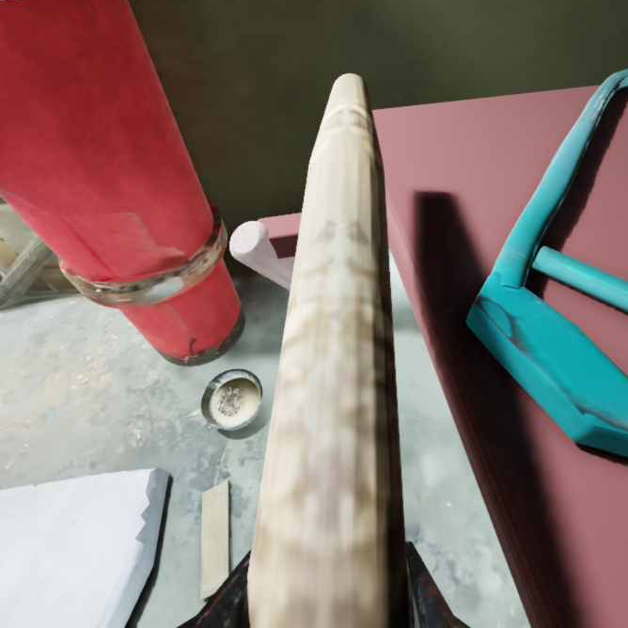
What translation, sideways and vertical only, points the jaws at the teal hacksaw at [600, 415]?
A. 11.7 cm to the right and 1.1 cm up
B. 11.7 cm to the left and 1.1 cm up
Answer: A
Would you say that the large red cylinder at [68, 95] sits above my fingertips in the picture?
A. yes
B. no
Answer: A
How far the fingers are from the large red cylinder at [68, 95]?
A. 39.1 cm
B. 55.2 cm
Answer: A
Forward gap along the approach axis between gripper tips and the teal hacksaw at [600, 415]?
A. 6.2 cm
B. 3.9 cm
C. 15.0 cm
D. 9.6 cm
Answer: A
